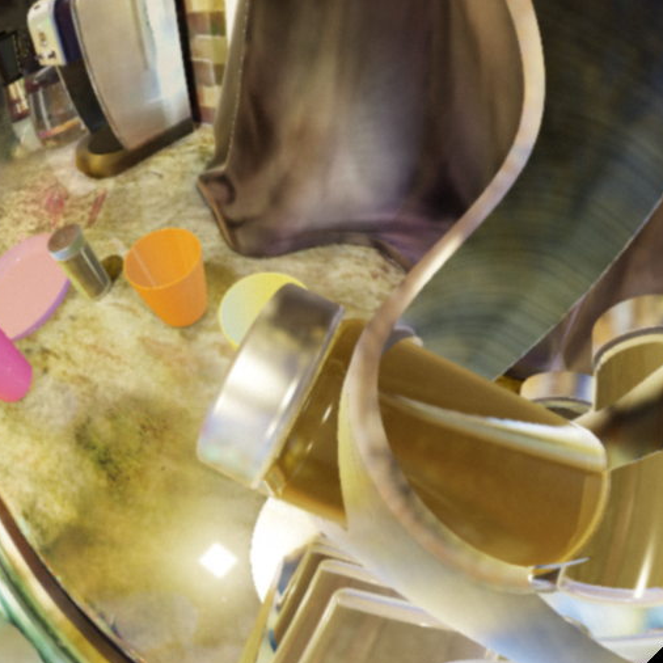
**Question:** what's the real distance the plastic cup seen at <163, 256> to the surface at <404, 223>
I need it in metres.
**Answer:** 0.288 m.

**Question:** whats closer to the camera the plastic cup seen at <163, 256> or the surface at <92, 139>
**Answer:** The plastic cup seen at <163, 256>.

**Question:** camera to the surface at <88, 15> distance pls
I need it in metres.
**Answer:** 0.238 m.

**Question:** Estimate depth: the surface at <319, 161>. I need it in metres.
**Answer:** 0.327 m.

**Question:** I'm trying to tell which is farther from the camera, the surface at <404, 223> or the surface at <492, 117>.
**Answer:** The surface at <404, 223>.

